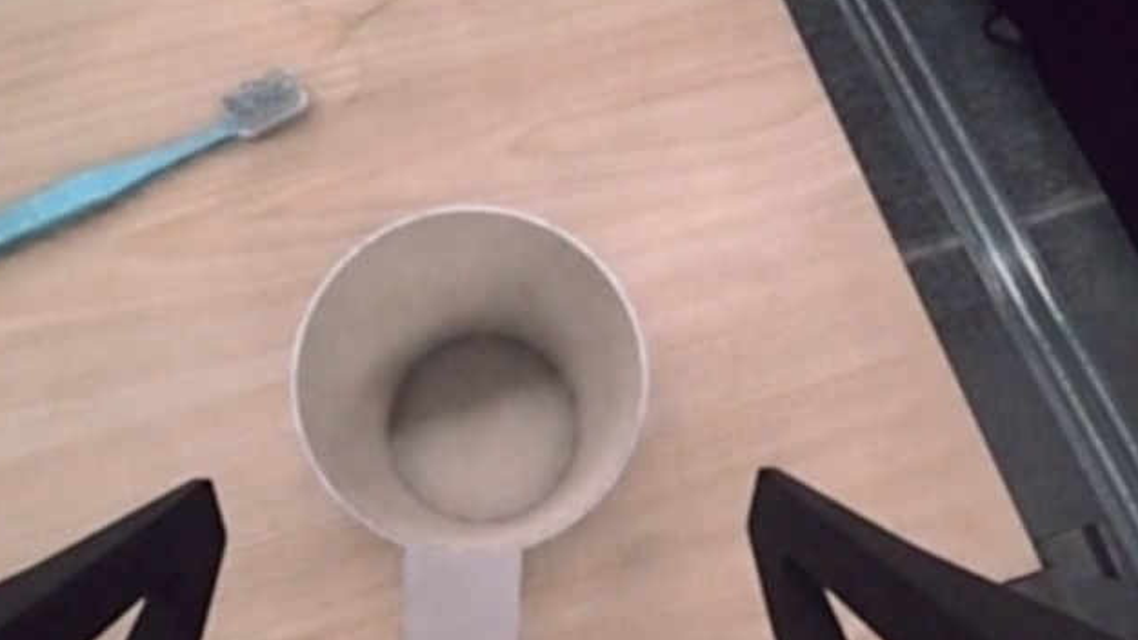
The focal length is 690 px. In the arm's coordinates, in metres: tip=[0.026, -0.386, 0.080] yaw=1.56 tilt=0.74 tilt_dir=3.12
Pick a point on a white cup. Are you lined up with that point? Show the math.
White cup: pixel (455, 384)
Where the gripper would land if lowered vertically: (495, 503)
Gap right in the image ≈ -0.013 m
Gap up in the image ≈ 0.041 m
Image right, in the arm's axes = (cos(yaw), sin(yaw)) = (cos(1.56), sin(1.56)) = (0.011, 1.000)
Image up, in the arm's axes = (-sin(yaw), cos(yaw)) = (-1.000, 0.011)
Move = gap right × image right + gap up × image up = -0.013 × (0.011, 1.000) + 0.041 × (-1.000, 0.011) = (-0.041, -0.013) m
Target = tip + move = (0.026, -0.386) + (-0.041, -0.013) = (-0.015, -0.399) m
Distance to move = √((-0.041)² + (-0.013)²) = 0.043 m
Lined up (within 0.02 m)? 0.043 ≥ 0.02, so no
